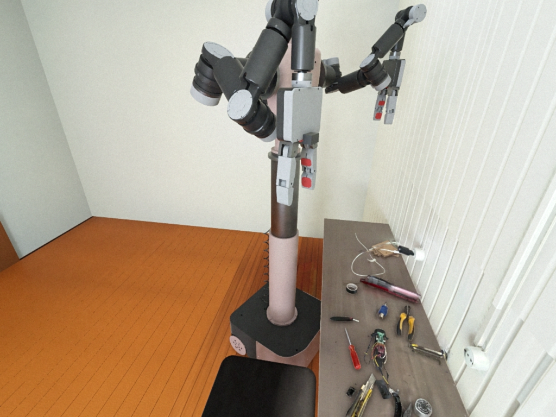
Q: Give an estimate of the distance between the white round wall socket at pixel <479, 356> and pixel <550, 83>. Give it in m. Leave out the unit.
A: 0.657
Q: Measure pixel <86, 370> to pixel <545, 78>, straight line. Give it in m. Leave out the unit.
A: 2.334
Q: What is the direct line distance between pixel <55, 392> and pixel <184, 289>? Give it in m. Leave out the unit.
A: 0.920
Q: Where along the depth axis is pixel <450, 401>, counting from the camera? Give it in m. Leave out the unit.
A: 0.774
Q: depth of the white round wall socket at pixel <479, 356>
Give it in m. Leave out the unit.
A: 0.689
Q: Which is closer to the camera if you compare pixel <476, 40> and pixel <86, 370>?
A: pixel <476, 40>
